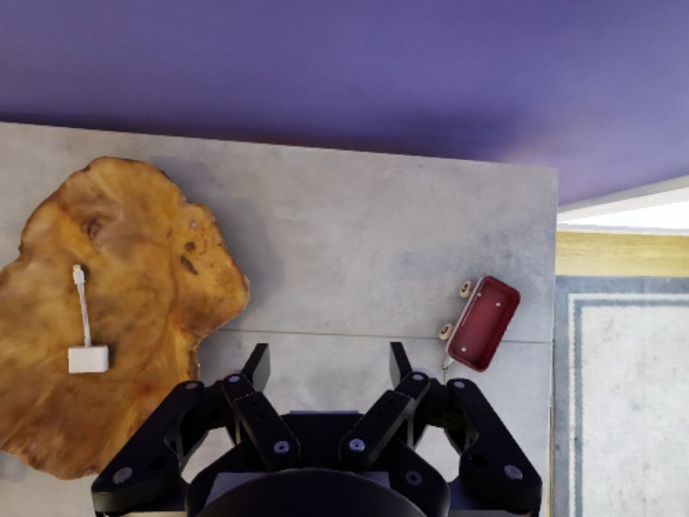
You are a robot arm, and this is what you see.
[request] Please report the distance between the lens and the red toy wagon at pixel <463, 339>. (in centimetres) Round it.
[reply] 36 cm.
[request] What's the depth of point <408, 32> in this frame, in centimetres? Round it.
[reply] 23 cm.
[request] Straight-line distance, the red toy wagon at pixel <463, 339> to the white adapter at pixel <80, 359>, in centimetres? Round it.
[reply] 42 cm.
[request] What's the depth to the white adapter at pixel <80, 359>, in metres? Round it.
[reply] 0.33 m.
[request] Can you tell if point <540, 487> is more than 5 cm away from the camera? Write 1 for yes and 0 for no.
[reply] 1
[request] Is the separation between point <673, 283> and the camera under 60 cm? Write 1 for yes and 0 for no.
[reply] 0
